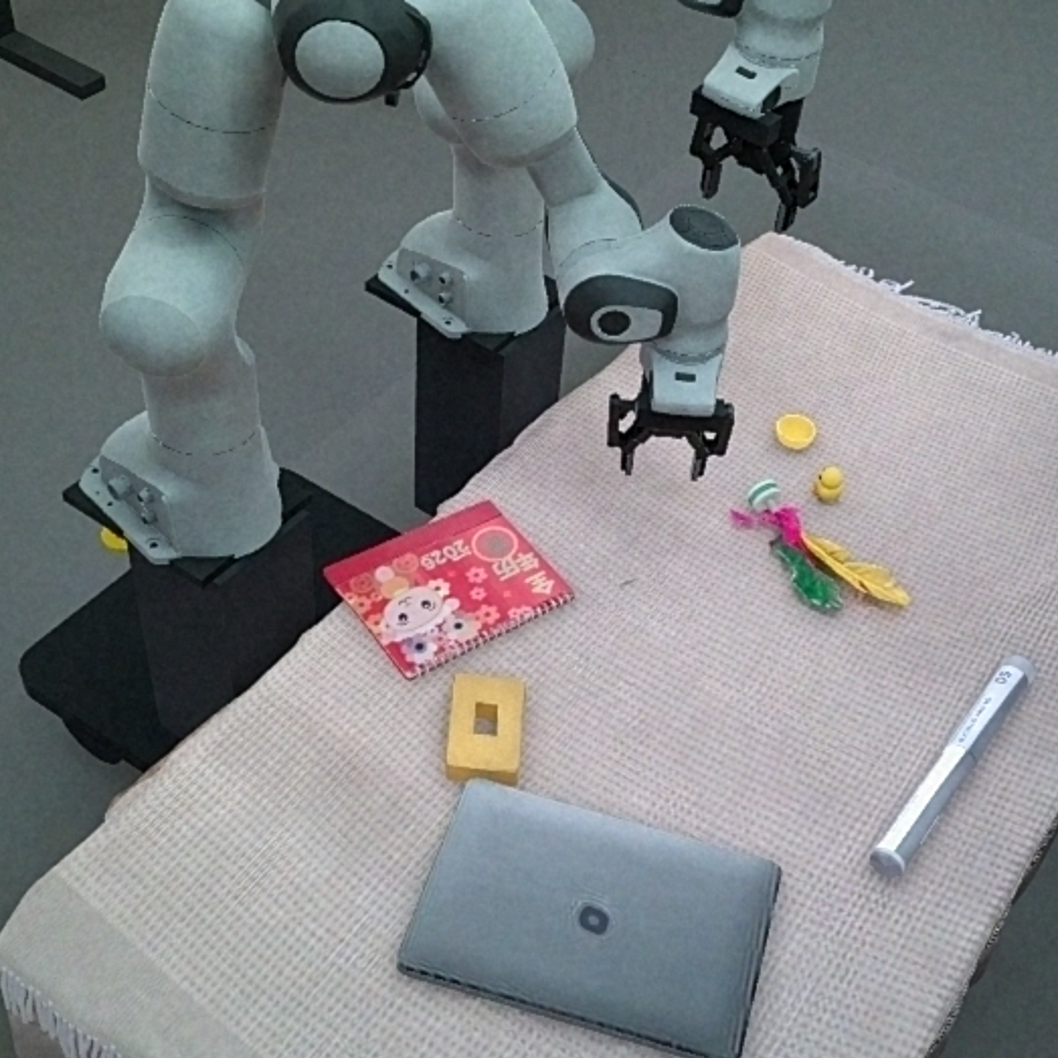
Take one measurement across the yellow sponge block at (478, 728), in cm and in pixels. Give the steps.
Actual size ≈ 7.1 cm
Endpoints: (449, 726), (521, 733)
Size in the image = √((521 − 449)² + (733 − 726)²) = 72 px
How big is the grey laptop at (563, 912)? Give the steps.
Actual size ≈ 31.4 cm
Endpoints: (429, 874), (760, 968)
Size in the image = √((760 − 429)² + (968 − 874)²) = 344 px
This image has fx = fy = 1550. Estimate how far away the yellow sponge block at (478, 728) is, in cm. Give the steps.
Distance = focal length × actual size ÷ size in the image = 1550 × 7.1 ÷ 72 = 152.8 cm
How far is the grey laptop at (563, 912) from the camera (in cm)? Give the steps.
Distance = focal length × actual size ÷ size in the image = 1550 × 31.4 ÷ 344 = 141.5 cm
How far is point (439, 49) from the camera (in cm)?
125.3
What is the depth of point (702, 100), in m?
1.536
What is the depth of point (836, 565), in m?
1.744
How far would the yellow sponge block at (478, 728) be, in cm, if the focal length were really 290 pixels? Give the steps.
Distance = focal length × actual size ÷ size in the image = 290 × 7.1 ÷ 72 = 28.6 cm
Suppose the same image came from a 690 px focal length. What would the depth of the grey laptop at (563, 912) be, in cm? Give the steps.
Distance = focal length × actual size ÷ size in the image = 690 × 31.4 ÷ 344 = 63.0 cm
